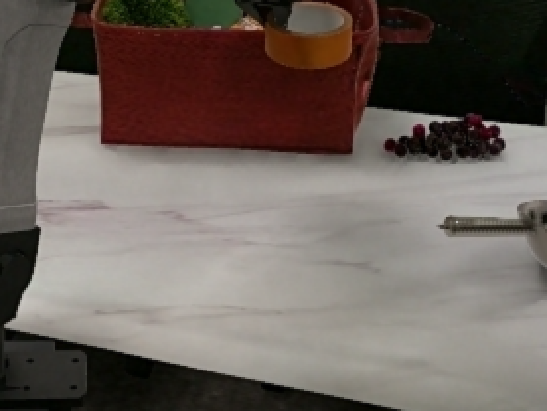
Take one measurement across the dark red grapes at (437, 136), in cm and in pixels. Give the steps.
Actual span ~ 14.9 cm
Edges: (385, 140), (499, 133)
Apparent span = sqrt((499 - 385)**2 + (140 - 133)**2) = 114 px
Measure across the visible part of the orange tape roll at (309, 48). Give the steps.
Actual span ~ 9.3 cm
Edges: (264, 35), (351, 35)
Apparent span = 351 - 264 = 87 px
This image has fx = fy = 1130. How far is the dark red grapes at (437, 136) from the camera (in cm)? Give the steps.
Depth = focal length * actual span / apparent span = 1130 * 14.9 / 114 = 147.7 cm
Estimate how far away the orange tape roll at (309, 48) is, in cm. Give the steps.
Depth = focal length * actual span / apparent span = 1130 * 9.3 / 87 = 120.8 cm
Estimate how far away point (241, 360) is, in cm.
102.8
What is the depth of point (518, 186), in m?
1.345
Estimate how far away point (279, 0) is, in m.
1.192
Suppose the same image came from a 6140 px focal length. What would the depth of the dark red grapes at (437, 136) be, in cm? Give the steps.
Depth = focal length * actual span / apparent span = 6140 * 14.9 / 114 = 802.5 cm
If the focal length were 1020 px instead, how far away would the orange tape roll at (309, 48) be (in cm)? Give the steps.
Depth = focal length * actual span / apparent span = 1020 * 9.3 / 87 = 109.0 cm
